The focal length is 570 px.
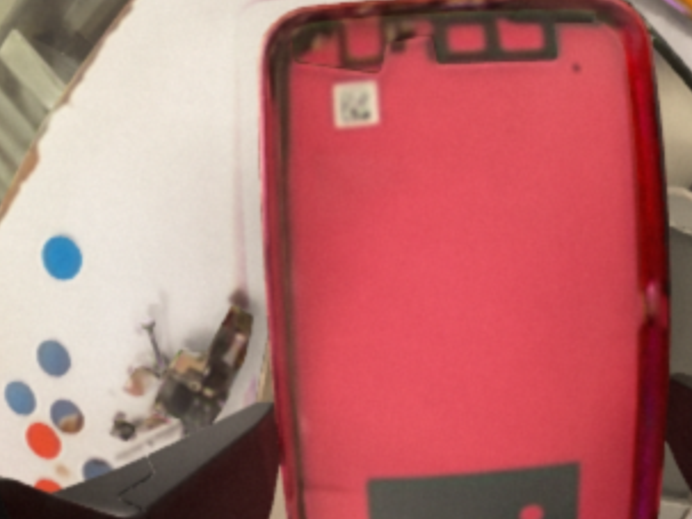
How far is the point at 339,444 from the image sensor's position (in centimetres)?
11.0

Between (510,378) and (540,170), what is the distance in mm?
40

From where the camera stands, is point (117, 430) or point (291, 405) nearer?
point (291, 405)

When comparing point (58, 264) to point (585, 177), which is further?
point (58, 264)

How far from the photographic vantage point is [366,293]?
107mm

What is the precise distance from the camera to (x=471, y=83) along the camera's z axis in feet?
0.337

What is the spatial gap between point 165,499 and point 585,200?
8.8 centimetres

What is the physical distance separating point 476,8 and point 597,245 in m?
0.051

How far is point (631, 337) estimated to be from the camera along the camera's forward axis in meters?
0.103

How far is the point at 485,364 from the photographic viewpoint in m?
0.106

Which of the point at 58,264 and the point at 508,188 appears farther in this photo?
the point at 58,264

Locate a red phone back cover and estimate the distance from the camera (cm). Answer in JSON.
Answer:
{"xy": [487, 115], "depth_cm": 10.3}

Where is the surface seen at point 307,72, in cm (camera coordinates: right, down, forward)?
(-0.8, -3.6, 10.5)

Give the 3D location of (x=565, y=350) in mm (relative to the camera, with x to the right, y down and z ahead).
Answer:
(42, 18, 105)

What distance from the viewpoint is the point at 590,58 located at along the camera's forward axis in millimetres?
100

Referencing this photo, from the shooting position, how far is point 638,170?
3.95 inches

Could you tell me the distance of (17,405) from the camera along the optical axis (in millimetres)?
161

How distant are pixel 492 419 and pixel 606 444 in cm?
2.6
